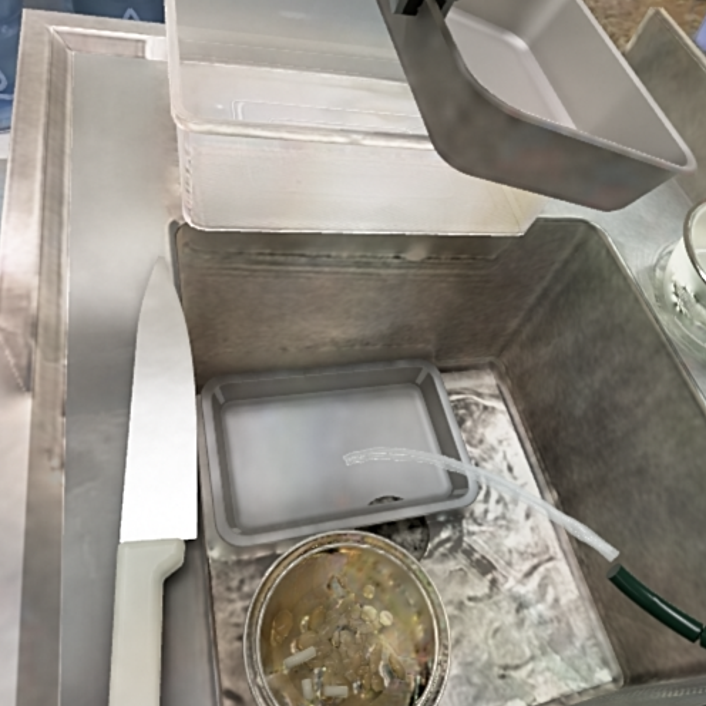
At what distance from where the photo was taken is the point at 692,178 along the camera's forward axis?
718 mm

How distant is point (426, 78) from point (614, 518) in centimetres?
52.8

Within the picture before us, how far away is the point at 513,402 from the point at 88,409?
586mm

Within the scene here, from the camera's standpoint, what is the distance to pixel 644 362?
60.1 centimetres

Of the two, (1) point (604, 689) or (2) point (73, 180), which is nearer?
(2) point (73, 180)

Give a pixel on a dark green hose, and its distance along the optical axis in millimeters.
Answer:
(648, 602), 451 millimeters

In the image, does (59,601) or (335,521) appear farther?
(335,521)

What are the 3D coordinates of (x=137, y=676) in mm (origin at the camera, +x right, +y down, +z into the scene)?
(-111, 167, 316)

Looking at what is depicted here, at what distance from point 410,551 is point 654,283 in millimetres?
399

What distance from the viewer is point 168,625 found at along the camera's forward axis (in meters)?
0.348

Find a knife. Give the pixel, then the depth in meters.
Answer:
[165, 525], 0.368 meters

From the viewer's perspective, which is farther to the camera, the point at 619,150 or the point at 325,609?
the point at 325,609

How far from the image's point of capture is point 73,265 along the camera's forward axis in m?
0.471

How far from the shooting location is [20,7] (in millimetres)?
1425

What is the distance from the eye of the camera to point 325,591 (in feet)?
2.126

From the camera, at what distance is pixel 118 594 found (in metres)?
0.336

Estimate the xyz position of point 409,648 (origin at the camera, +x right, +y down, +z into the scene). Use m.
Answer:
(0.059, 0.308, 0.624)

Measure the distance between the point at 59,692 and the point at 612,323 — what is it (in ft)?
1.902

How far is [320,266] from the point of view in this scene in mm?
613
